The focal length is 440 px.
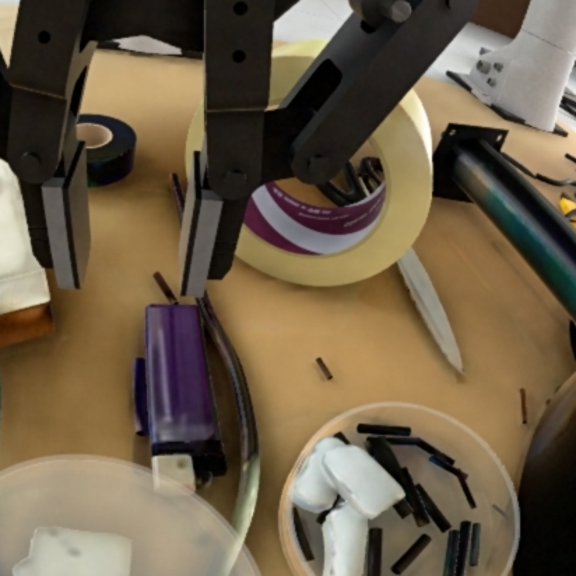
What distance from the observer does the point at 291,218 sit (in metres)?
0.241

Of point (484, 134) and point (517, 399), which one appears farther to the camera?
point (484, 134)

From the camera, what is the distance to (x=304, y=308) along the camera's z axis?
22.5cm

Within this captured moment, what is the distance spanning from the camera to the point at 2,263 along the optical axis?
0.462 feet

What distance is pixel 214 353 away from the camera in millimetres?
193

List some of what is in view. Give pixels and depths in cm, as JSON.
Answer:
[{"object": "small white chunk", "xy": [339, 541], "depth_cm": 13.4}, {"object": "small white block", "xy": [365, 484], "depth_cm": 14.8}, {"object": "purple lighter", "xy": [189, 389], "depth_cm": 16.3}]

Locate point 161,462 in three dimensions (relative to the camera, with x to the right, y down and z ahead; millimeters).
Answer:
(-42, 61, 140)

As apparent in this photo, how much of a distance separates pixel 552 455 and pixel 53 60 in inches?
8.37

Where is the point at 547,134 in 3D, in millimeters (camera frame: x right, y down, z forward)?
(445, -240, 628)

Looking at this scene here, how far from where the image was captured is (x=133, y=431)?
0.156 m

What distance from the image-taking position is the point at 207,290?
21.8 cm

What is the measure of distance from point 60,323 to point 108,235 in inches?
2.55

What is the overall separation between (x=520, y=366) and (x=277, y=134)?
0.676 ft

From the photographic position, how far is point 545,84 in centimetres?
57.2

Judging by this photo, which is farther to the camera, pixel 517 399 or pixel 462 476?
pixel 517 399

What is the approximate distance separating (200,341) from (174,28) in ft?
0.435

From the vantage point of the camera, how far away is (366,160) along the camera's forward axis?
344 millimetres

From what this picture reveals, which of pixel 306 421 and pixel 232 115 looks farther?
pixel 306 421
